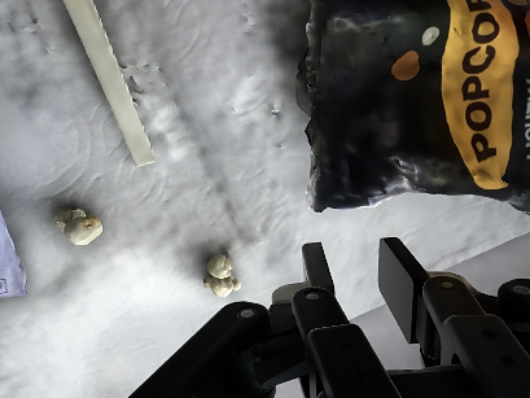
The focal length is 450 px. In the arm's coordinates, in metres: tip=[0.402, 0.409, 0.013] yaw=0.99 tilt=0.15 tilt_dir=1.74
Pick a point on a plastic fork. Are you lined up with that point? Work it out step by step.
Plastic fork: at (122, 110)
Spot straight below the gripper: (309, 224)
Error right in the picture ≈ -0.085 m
Error up in the picture ≈ 0.062 m
Picture right, in the arm's axes = (cos(yaw), sin(yaw)) = (cos(0.99), sin(0.99)) = (0.549, 0.836)
Picture up, in the arm's axes = (-sin(yaw), cos(yaw)) = (-0.836, 0.549)
Move = error right · picture right + error up · picture up = -0.085 · (0.549, 0.836) + 0.062 · (-0.836, 0.549) = (-0.098, -0.037) m
Goal = tip + move = (0.402, 0.409) + (-0.098, -0.037) = (0.304, 0.372) m
Distance to move = √((-0.098)² + (-0.037)²) = 0.105 m
Lined up (within 0.02 m)? 0.105 ≥ 0.02, so no
